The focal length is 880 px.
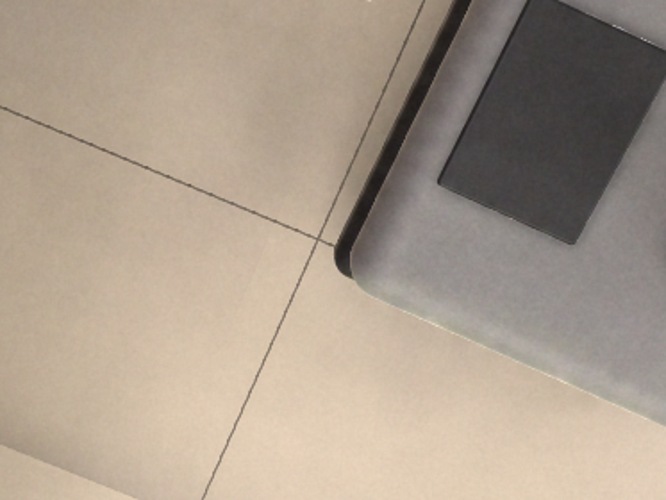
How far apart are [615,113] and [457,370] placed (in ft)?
1.336

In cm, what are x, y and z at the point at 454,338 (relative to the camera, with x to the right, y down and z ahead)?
(15.0, 11.0, 112.3)

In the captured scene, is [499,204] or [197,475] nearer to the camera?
[499,204]

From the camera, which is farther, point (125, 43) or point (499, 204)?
point (125, 43)

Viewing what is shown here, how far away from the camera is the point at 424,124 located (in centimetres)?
87.9

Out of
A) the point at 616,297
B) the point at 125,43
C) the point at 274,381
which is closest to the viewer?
the point at 616,297

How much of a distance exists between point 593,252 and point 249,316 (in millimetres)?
426

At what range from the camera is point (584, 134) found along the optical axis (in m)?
0.861

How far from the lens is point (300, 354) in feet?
3.679

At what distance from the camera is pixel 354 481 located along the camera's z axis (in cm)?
116.4

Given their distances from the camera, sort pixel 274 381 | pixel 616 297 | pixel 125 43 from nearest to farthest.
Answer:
pixel 616 297 < pixel 125 43 < pixel 274 381

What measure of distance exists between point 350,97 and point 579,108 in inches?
11.41

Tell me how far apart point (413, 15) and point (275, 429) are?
1.776 feet

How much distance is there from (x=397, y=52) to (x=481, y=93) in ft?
0.705

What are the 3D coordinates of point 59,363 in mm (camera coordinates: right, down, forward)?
(-352, 146, 1114)

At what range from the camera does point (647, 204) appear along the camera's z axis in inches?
34.87

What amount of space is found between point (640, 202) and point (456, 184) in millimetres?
179

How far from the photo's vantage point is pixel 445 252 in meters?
0.890

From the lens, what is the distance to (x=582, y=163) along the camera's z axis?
2.845 feet

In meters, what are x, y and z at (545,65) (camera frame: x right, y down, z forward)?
(0.196, -0.172, 0.844)

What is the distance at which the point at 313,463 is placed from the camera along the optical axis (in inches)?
45.53

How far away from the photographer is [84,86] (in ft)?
3.394
